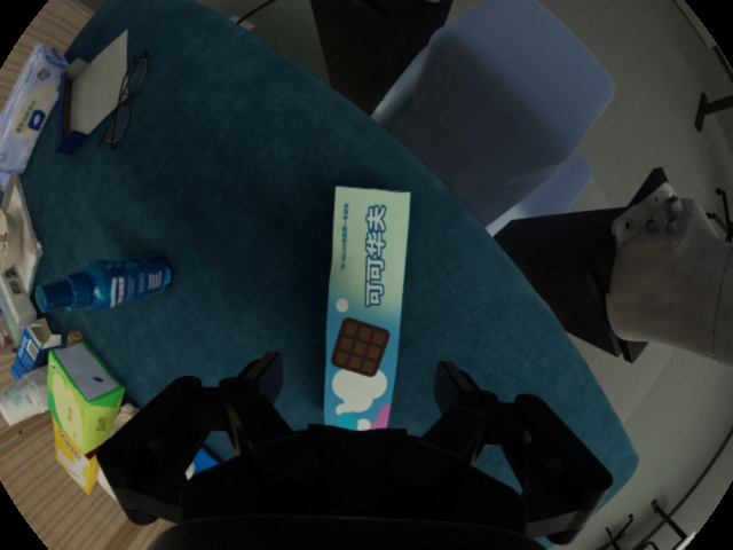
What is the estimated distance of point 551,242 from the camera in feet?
1.241

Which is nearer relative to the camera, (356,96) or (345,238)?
(345,238)

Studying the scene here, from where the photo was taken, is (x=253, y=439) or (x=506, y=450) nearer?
(x=253, y=439)

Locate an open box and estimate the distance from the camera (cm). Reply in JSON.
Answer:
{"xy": [105, 78], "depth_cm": 22.0}

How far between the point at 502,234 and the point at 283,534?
26.08 inches

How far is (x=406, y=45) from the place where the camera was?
317 millimetres

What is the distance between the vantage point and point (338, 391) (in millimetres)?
214

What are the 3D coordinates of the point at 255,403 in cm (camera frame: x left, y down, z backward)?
(3.4, 3.9, -7.8)

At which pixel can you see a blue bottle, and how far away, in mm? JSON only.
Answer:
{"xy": [144, 272], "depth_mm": 210}

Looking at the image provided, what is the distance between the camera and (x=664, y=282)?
0.549 ft

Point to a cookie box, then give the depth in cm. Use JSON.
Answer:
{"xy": [375, 353], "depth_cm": 21.1}

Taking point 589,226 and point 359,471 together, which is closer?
point 359,471

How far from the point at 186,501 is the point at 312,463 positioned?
0.032 meters

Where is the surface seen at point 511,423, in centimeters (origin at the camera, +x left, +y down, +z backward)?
(-5.5, 5.6, -9.0)

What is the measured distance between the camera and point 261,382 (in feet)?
0.360

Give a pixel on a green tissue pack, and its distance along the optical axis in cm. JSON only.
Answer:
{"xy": [73, 371], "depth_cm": 21.3}

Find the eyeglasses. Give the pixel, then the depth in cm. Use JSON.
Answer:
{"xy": [134, 71], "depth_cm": 21.9}

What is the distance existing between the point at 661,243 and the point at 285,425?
0.327 metres

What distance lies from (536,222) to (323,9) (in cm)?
51.4

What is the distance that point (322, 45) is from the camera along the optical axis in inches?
15.26

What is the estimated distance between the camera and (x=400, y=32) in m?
0.278

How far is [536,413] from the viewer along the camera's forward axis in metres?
0.083
